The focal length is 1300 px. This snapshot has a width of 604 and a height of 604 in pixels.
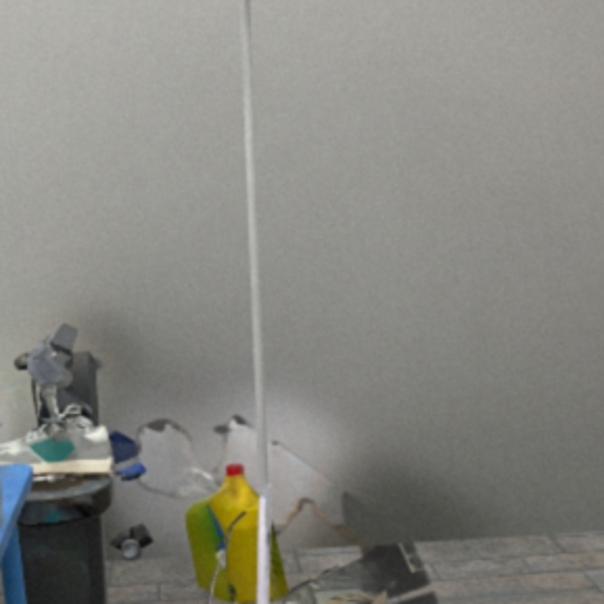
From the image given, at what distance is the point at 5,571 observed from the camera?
2.377m

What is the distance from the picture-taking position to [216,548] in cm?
296.7

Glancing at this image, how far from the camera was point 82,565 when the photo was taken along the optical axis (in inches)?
102.57

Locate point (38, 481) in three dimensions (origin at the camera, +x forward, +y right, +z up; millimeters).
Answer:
(2610, -528, -360)

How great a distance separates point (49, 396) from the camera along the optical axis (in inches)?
102.21

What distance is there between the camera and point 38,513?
8.261 feet

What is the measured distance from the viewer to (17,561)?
7.812ft

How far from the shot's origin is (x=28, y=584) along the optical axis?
258.7 cm

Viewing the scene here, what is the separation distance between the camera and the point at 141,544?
264.3 cm

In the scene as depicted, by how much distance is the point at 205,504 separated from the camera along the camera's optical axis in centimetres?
296.7
